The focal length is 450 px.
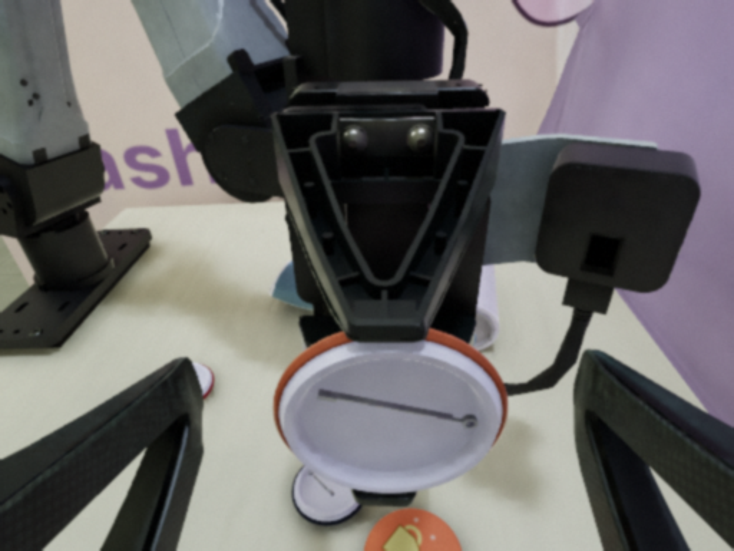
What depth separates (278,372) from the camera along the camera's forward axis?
35.0cm

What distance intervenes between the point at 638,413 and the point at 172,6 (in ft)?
0.849

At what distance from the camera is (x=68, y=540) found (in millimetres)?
250

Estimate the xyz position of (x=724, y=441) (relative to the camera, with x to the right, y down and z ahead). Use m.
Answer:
(0.049, 0.023, 0.062)

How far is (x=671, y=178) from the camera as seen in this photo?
13.1 cm

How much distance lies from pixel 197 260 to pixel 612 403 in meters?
0.486

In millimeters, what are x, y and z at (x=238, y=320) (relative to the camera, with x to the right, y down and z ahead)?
(-116, 41, 409)

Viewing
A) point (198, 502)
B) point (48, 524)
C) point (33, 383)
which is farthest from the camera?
point (33, 383)

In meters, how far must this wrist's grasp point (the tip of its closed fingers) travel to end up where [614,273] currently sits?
0.099

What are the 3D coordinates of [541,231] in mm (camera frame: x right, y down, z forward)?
(60, -15, 157)

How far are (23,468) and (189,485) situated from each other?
3.9 centimetres

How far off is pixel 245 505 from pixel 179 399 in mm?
201

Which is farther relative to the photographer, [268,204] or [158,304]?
[268,204]

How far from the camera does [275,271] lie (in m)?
0.476

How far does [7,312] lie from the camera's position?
0.408 meters

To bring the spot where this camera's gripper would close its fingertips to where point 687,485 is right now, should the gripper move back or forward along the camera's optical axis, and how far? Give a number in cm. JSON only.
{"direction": "back", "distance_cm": 3.8}

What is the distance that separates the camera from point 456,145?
119 mm

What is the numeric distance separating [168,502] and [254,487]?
203 mm

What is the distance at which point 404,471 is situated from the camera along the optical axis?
0.108 m

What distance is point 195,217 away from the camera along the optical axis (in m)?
0.604

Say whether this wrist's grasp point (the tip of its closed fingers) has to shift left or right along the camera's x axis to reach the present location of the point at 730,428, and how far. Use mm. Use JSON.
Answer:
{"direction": "right", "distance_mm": 49}

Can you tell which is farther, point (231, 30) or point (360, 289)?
point (231, 30)

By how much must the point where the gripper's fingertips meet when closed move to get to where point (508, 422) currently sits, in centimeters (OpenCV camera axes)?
(9.0, 7.4, 19.9)

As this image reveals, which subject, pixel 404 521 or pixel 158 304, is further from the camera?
pixel 158 304

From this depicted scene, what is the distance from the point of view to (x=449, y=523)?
246mm

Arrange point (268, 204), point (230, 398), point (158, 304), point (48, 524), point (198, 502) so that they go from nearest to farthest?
point (48, 524)
point (198, 502)
point (230, 398)
point (158, 304)
point (268, 204)

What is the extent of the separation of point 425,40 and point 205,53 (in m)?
0.109
